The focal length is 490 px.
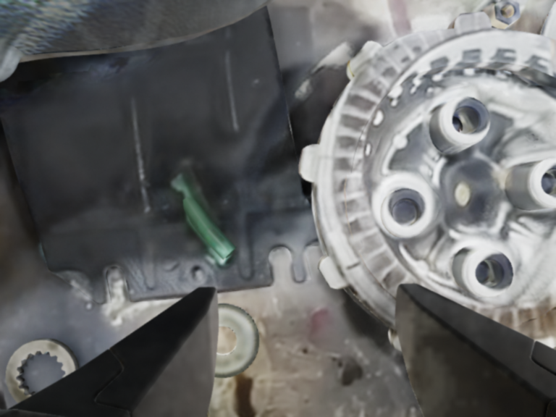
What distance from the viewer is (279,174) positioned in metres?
0.19

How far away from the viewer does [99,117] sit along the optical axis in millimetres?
190

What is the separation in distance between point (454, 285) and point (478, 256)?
15 mm

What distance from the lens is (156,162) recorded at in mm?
190

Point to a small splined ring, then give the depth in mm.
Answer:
[72,362], 194 mm

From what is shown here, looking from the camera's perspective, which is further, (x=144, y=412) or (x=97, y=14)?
(x=97, y=14)

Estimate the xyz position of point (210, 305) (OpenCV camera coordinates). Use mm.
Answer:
(-13, 19, 96)

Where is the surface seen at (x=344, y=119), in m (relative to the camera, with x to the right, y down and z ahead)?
(0.023, -0.030, 0.166)

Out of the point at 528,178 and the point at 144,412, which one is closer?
the point at 144,412

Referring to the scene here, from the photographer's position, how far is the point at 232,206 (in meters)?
0.19

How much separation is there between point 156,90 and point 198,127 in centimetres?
2.2

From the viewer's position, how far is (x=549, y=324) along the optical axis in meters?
0.16

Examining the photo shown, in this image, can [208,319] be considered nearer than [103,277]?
Yes

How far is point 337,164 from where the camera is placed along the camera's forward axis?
0.17 m

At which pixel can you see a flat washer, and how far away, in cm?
(239, 363), 19.5 cm

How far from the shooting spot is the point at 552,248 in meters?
0.17

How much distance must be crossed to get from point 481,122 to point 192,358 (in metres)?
0.13

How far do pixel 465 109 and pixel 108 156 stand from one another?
0.431ft

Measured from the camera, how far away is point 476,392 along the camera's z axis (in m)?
0.07
